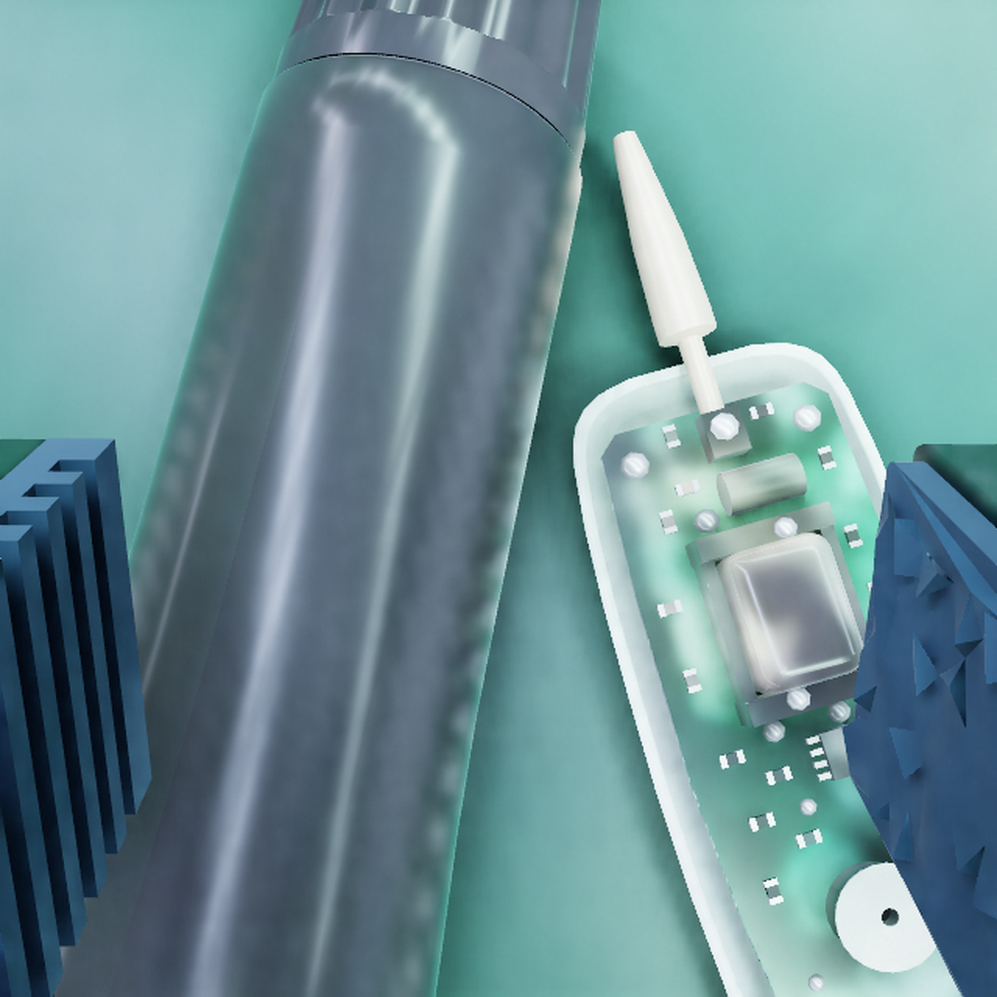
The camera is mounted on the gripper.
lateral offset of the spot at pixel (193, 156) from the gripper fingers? Looks like 3.6 centimetres to the left.
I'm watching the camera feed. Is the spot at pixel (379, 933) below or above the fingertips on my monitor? In the photo, the spot at pixel (379, 933) is below the fingertips.
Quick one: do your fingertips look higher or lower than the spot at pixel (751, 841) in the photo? The fingertips are higher in the photo.
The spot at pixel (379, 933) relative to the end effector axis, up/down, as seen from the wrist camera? Nudge it 3.5 centimetres down.
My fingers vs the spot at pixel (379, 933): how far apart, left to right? Probably 0.9 centimetres to the left.
